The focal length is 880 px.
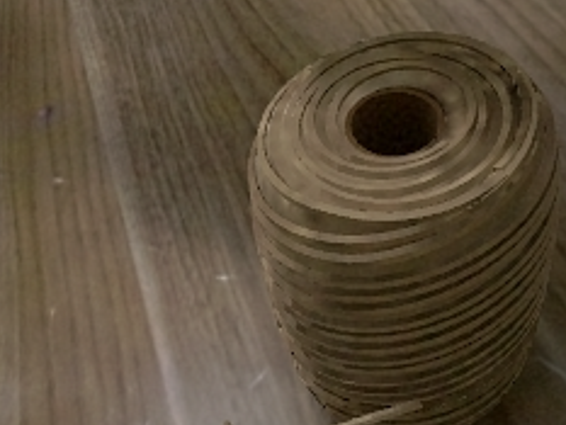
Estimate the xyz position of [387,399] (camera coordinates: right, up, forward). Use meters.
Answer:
(0.024, -0.045, 0.220)

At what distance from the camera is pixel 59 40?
402mm

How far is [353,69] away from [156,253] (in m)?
0.133

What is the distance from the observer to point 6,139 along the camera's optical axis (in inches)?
14.36

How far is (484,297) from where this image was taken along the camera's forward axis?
189mm

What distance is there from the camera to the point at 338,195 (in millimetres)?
177

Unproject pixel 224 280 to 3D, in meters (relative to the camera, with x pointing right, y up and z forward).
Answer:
(-0.020, -0.022, 0.295)

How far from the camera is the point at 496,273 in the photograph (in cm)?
18.6

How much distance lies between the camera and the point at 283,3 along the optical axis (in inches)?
15.03

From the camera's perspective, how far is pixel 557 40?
0.333 meters

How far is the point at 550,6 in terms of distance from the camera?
345 mm

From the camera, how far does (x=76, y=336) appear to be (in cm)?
29.3

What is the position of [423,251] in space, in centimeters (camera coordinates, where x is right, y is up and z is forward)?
(2.6, -0.7, 17.4)
